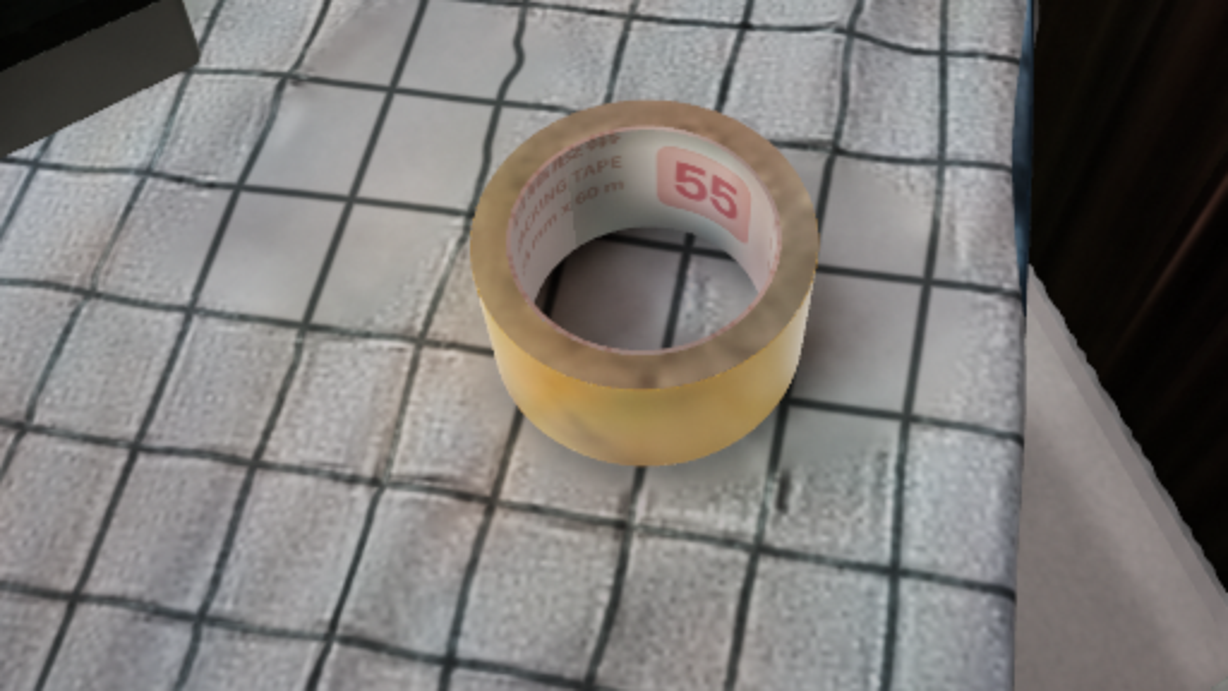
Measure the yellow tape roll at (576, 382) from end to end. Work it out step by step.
Actual size ≈ 10.4 cm
Edges: (643, 100), (643, 464)
Size in the image = 464 − 100 = 364 px
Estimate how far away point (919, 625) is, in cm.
32.9
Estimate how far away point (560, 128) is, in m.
0.35
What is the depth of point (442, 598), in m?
0.34
